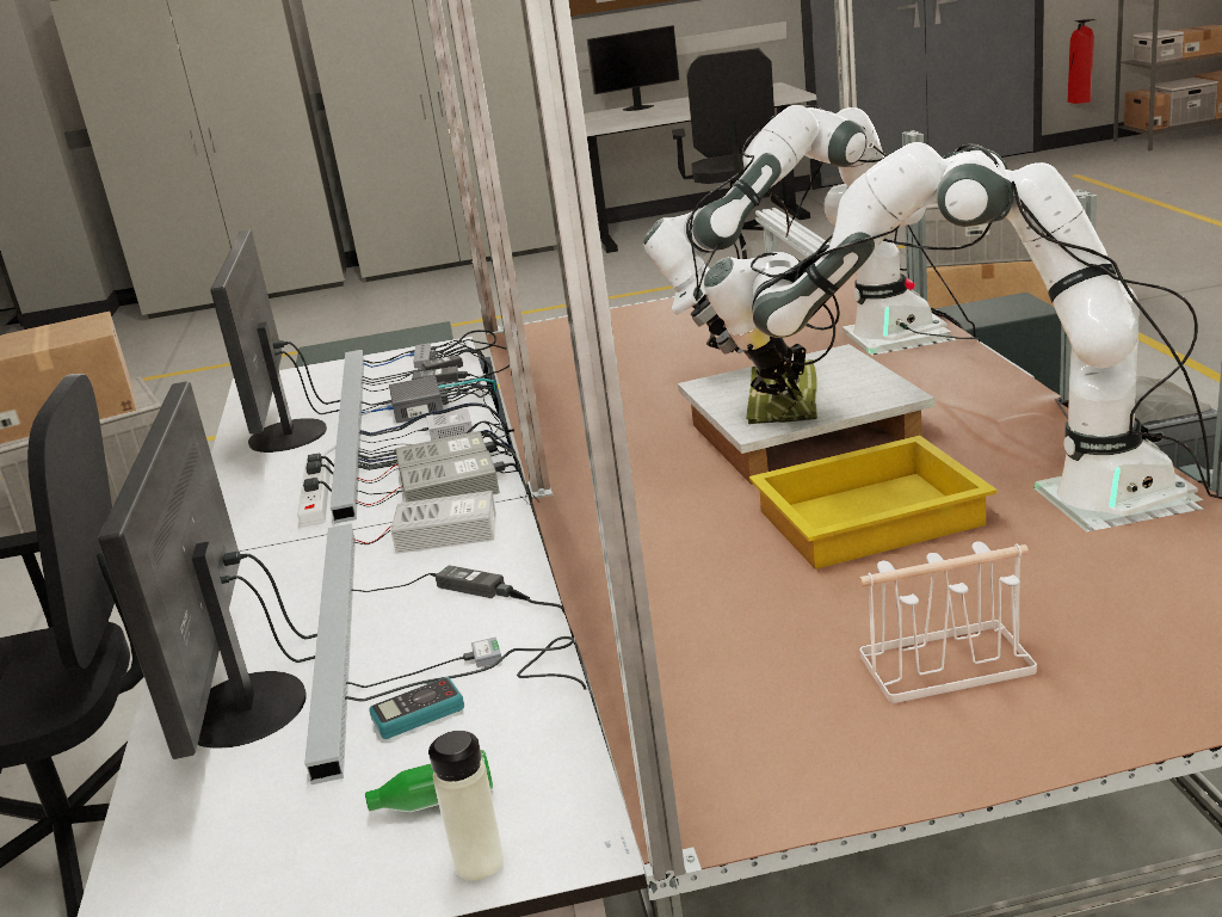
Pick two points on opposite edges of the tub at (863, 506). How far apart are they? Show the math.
True size: about 38.3 cm
Edges: (773, 525), (976, 474)
Apparent size = sqrt((976 - 773)^2 + (525 - 474)^2) = 209 px
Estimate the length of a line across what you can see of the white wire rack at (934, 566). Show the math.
True size: about 20.3 cm
Edges: (934, 552), (961, 688)
Apparent size = sqrt((961 - 934)^2 + (688 - 552)^2) = 139 px
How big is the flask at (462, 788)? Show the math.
True size: about 20.2 cm
Edges: (450, 731), (482, 878)
Apparent size = sqrt((482 - 450)^2 + (878 - 731)^2) = 150 px
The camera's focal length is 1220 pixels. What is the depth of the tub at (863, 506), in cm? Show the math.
Depth = focal length * true size / apparent size = 1220 * 38.3 / 209 = 223.6 cm
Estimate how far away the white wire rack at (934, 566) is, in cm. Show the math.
Depth = focal length * true size / apparent size = 1220 * 20.3 / 139 = 178.2 cm
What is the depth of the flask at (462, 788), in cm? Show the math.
Depth = focal length * true size / apparent size = 1220 * 20.2 / 150 = 164.3 cm
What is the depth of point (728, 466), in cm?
260.8
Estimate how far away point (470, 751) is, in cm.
151.1
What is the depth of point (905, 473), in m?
2.443
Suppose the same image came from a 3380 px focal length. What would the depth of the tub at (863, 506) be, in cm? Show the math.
Depth = focal length * true size / apparent size = 3380 * 38.3 / 209 = 619.4 cm
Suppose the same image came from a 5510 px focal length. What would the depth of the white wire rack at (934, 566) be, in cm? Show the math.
Depth = focal length * true size / apparent size = 5510 * 20.3 / 139 = 804.7 cm
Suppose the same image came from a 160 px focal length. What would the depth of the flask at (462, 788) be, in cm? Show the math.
Depth = focal length * true size / apparent size = 160 * 20.2 / 150 = 21.5 cm
